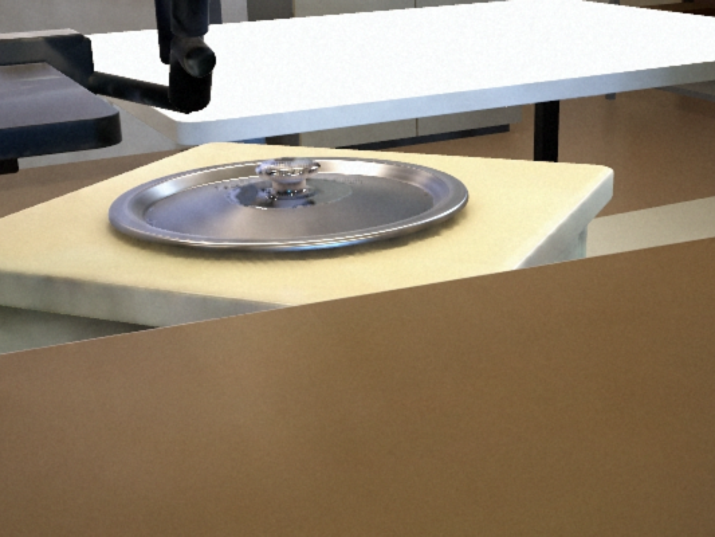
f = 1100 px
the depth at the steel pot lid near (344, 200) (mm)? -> approximately 295mm
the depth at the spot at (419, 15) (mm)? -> approximately 1576mm
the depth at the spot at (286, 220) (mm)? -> approximately 282mm
